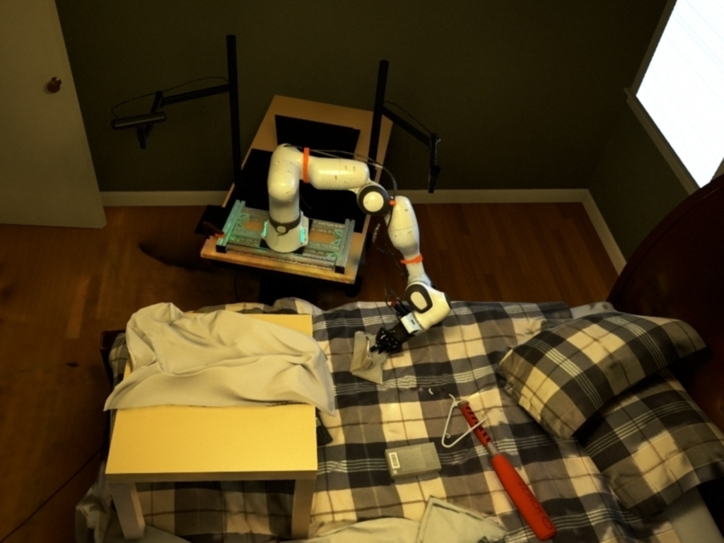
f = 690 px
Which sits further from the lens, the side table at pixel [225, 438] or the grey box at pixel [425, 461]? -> grey box
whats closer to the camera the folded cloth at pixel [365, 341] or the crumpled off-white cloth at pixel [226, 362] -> crumpled off-white cloth
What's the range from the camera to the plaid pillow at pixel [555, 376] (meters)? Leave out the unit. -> 2.44
